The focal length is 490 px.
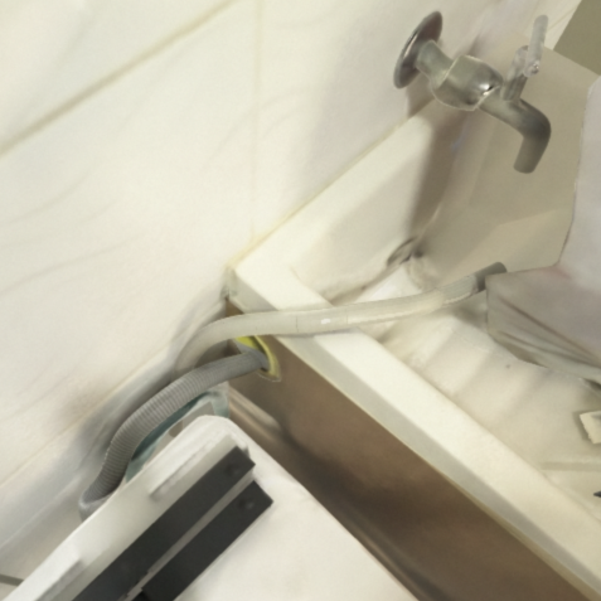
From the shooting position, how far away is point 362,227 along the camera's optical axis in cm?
54.9

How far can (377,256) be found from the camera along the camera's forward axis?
62.0 centimetres

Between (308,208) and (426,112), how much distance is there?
7.08 inches

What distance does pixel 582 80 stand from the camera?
63.5 cm

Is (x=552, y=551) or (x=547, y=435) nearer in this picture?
(x=552, y=551)

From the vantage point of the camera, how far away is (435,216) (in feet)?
2.270

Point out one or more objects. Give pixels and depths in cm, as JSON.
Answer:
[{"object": "metal tap", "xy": [418, 52], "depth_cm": 48.4}]

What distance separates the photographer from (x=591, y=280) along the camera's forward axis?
0.381 meters

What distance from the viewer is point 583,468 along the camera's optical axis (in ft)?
1.455

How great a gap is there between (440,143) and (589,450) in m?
0.341

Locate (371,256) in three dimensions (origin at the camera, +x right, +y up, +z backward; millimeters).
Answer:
(73, 40, -606)

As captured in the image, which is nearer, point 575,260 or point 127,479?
point 575,260

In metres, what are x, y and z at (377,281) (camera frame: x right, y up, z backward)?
(0.090, 0.013, -0.663)

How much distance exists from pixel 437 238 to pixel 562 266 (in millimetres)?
345

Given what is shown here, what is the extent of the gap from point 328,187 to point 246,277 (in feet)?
0.436

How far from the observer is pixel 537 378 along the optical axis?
1.667ft

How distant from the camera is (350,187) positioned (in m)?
0.530
